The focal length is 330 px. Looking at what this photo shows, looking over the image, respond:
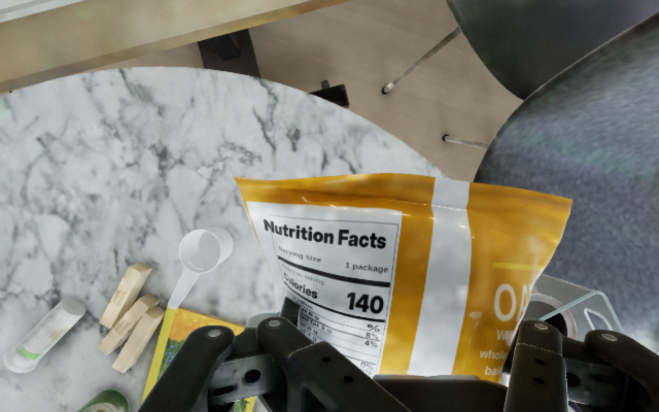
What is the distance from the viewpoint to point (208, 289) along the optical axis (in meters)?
0.401

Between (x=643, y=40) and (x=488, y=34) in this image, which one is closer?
(x=643, y=40)

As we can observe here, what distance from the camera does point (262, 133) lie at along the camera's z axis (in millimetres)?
395

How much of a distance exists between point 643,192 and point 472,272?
84.6 cm

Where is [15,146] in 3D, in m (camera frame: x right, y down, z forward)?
(-0.372, -0.070, 0.395)

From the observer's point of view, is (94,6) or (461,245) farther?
(94,6)

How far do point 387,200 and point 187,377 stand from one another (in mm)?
83

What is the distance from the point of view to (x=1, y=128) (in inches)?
15.52

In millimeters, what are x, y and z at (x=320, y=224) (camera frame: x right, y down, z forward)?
(-3, 7, 120)

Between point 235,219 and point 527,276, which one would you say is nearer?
point 527,276

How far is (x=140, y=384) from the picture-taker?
40.4 centimetres

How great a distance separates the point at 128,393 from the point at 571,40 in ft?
3.147

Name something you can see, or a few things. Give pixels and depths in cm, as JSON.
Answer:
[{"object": "block", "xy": [130, 322], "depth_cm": 37.6}, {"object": "small tube", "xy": [72, 313], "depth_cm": 37.6}]

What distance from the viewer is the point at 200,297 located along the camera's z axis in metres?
0.401

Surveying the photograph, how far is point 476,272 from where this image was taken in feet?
0.367

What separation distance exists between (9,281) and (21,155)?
0.153 metres

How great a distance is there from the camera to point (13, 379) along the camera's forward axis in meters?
0.404

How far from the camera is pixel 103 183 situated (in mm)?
396
